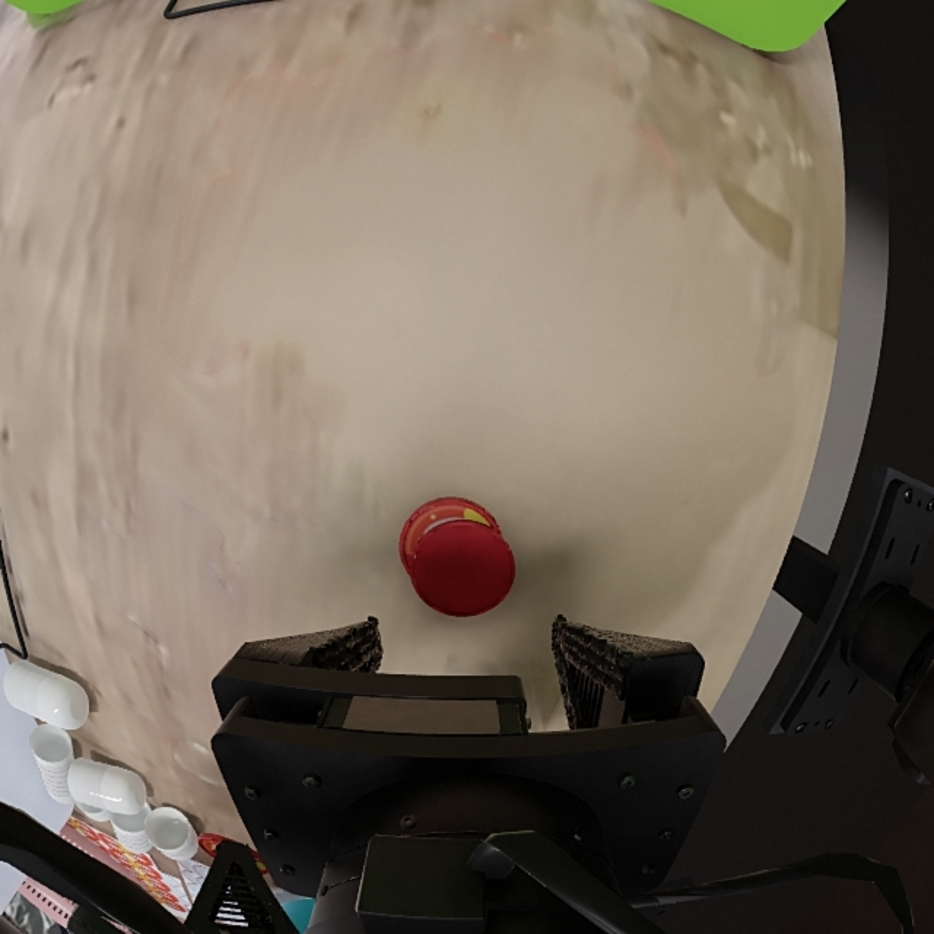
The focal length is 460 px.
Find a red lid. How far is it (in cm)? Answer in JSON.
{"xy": [485, 566], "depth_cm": 21.2}
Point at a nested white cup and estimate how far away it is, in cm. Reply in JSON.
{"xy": [50, 739], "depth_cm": 25.4}
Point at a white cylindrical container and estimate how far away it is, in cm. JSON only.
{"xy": [54, 689], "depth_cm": 21.4}
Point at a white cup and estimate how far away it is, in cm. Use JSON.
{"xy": [159, 834], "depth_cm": 25.6}
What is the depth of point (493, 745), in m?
0.071
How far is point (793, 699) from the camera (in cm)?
24.1
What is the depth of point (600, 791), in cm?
6.9
